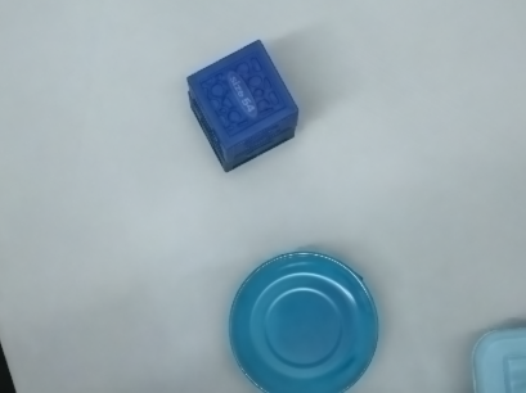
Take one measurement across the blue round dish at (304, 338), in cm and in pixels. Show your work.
Real size ≈ 9.7 cm
Edges: (228, 322), (377, 322)
Size in pixels = 377 − 228 = 149 px
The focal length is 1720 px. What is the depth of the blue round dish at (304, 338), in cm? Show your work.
Depth = focal length × real size / size in pixels = 1720 × 9.7 / 149 = 112.0 cm
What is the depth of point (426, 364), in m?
1.169
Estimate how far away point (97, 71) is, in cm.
120.5
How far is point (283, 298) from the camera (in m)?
1.131
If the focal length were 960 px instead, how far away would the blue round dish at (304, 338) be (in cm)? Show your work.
Depth = focal length × real size / size in pixels = 960 × 9.7 / 149 = 62.5 cm
